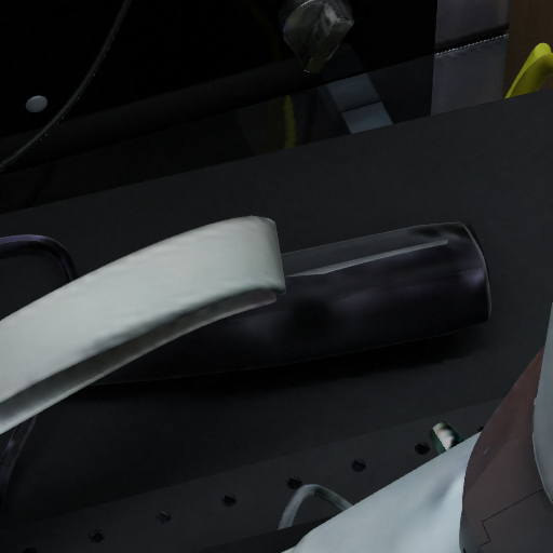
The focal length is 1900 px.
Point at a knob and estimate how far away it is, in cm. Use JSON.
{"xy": [320, 38], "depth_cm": 95.2}
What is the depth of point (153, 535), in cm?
70.2
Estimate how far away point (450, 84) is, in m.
1.057
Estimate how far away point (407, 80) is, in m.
1.042
